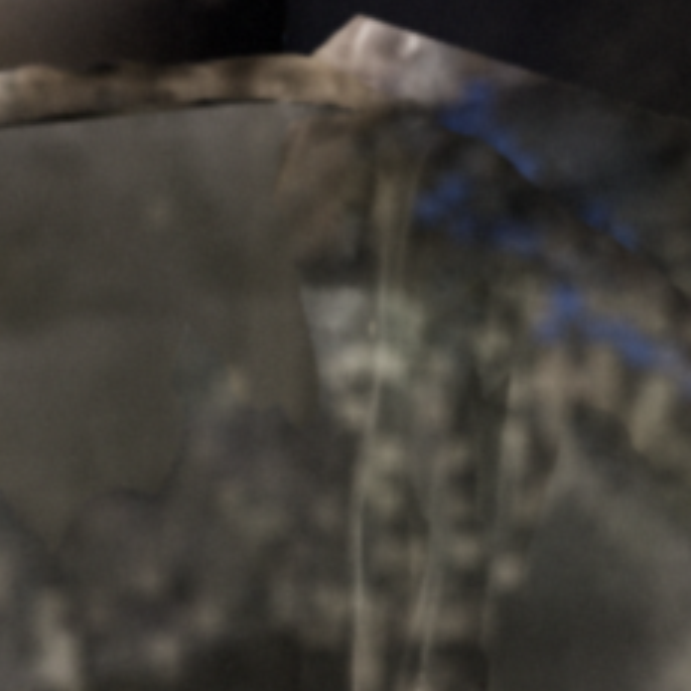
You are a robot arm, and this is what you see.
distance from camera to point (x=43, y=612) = 22.1 inches.
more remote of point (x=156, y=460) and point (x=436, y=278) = Point (x=156, y=460).
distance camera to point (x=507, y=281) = 17.5 inches.
